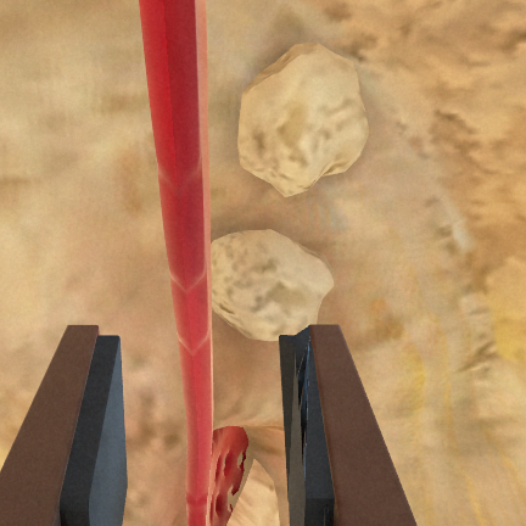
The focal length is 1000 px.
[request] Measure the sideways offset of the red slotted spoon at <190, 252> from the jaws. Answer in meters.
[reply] 0.002 m to the left
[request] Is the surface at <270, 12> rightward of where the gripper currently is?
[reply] yep
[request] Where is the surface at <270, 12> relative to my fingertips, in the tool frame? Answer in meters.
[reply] 0.014 m to the right, 0.031 m up, 0.124 m forward
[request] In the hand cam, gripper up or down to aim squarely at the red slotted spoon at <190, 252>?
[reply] up
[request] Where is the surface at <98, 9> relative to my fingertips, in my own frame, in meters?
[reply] 0.026 m to the left, 0.033 m up, 0.114 m forward
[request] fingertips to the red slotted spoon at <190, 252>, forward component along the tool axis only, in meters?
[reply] approximately 0.012 m
